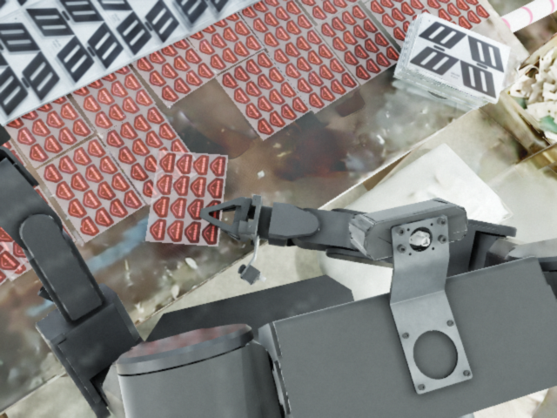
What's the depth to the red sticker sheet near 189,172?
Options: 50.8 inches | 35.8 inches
35.8 inches
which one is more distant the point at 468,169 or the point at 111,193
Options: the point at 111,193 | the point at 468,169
the point at 468,169
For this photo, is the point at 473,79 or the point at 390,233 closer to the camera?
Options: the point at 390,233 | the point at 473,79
the point at 390,233
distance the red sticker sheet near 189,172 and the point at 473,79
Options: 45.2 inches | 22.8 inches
22.8 inches
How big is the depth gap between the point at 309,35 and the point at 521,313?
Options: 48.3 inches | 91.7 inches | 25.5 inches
25.5 inches
